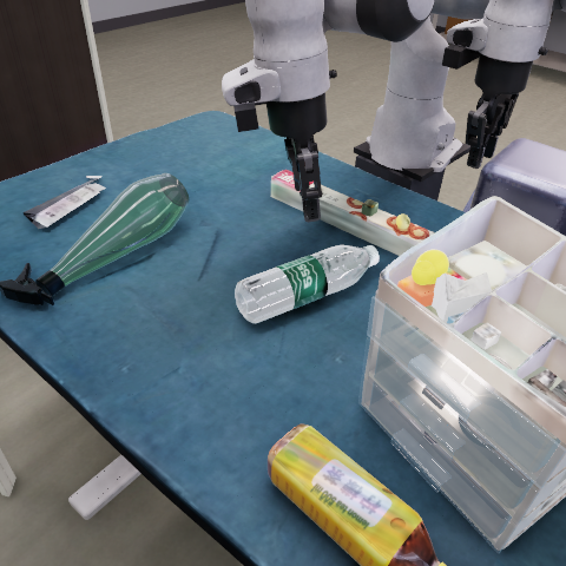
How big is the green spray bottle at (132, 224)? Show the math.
True span ≈ 21.2 cm
Opposite edges: (78, 279), (177, 179)
Span in the image = √((177 - 78)² + (279 - 179)²) = 141 px
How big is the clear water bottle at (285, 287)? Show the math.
True span ≈ 20.3 cm
Opposite edges: (237, 306), (368, 256)
Span in the image = √((368 - 237)² + (306 - 256)²) = 140 px
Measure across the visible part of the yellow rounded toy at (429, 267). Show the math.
True span ≈ 4.0 cm
Opposite edges: (414, 281), (445, 253)
Span in the image = √((445 - 414)² + (281 - 253)²) = 42 px
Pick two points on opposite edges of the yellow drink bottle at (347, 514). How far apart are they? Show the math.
True span ≈ 6.7 cm
Opposite edges: (328, 535), (379, 481)
Span in the image = √((379 - 328)² + (535 - 481)²) = 74 px
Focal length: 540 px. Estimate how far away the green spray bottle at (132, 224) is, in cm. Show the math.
Distance from the camera = focal length × true span / span in the image = 540 × 21.2 / 141 = 81.2 cm
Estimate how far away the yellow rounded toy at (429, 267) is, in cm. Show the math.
Distance from the camera = focal length × true span / span in the image = 540 × 4.0 / 42 = 51.4 cm
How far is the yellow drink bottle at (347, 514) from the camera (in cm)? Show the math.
Distance from the camera = focal length × true span / span in the image = 540 × 6.7 / 74 = 48.9 cm
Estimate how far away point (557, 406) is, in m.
0.39
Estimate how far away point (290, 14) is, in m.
0.58
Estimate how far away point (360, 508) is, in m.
0.47
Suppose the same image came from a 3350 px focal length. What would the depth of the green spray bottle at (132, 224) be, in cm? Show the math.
Distance from the camera = focal length × true span / span in the image = 3350 × 21.2 / 141 = 503.7 cm
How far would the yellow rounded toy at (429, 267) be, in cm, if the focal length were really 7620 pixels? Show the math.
Distance from the camera = focal length × true span / span in the image = 7620 × 4.0 / 42 = 725.7 cm
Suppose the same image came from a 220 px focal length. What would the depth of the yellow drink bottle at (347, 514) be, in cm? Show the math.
Distance from the camera = focal length × true span / span in the image = 220 × 6.7 / 74 = 19.9 cm
